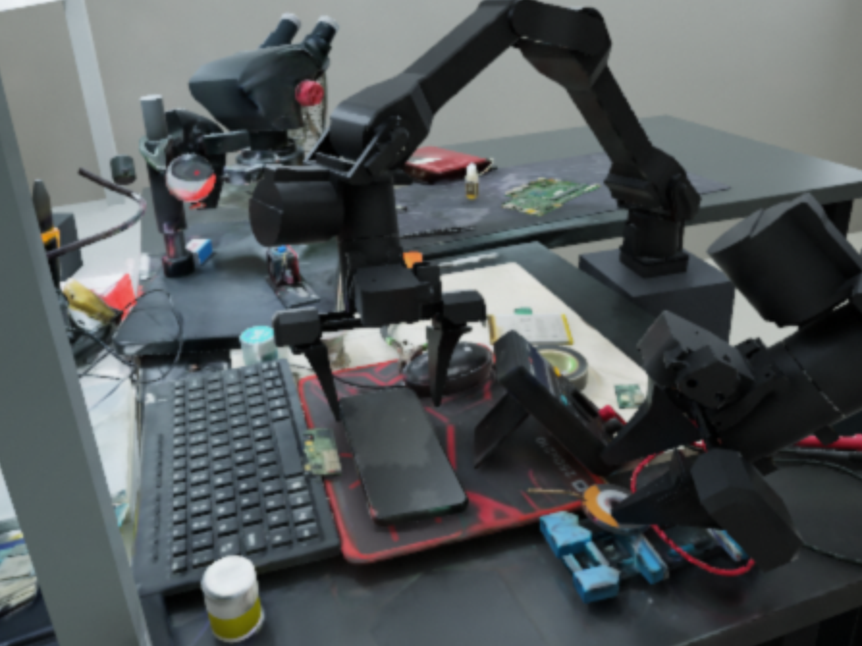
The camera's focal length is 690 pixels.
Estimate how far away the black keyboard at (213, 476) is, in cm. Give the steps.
True span ≈ 14.3 cm
Opposite edges: (136, 495), (304, 456)
Span in pixels = √((304 - 136)² + (495 - 456)²) = 172 px
Depth = focal length × true span / span in pixels = 690 × 14.3 / 172 = 57.4 cm
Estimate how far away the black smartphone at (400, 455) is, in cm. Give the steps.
True span ≈ 7.8 cm
Opposite edges: (356, 468), (441, 443)
Span in pixels = √((441 - 356)² + (468 - 443)²) = 89 px
Depth = focal length × true span / span in pixels = 690 × 7.8 / 89 = 60.5 cm
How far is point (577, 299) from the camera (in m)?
0.868
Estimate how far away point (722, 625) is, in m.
0.444
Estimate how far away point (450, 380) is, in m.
0.664
